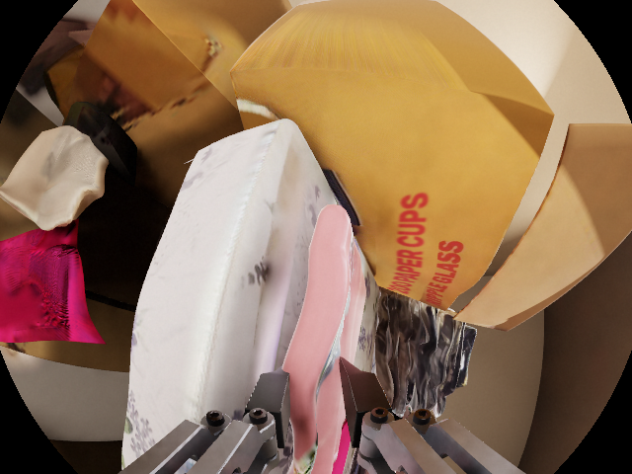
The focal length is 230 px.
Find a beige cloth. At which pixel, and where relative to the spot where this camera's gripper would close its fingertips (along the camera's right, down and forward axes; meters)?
(69, 156), offset (-0.383, -0.196, 0.075)

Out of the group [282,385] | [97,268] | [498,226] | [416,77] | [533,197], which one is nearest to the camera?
[282,385]

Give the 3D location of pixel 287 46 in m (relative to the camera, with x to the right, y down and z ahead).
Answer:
(-0.026, -0.179, 0.165)

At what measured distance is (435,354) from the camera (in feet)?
1.48

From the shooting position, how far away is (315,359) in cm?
8.9

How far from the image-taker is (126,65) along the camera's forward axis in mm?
161

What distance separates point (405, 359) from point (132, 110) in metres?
0.76

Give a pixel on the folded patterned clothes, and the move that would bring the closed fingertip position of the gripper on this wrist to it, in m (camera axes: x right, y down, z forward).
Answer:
[462, 375], offset (0.360, 0.271, 0.298)

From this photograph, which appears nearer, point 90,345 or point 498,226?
point 498,226

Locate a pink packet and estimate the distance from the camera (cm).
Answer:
(318, 355), 9.0 cm

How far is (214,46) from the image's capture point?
0.641ft

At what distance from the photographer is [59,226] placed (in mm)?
176

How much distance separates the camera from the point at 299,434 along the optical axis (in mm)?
82

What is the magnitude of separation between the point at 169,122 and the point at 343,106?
29.2 centimetres

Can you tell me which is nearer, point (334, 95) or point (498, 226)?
point (334, 95)

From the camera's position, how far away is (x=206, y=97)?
22.7cm

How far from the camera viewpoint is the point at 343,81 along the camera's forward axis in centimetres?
13.0

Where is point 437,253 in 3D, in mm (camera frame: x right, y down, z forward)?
(153, 20, 262)

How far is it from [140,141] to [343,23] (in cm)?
39.3

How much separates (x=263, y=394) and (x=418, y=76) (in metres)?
0.18
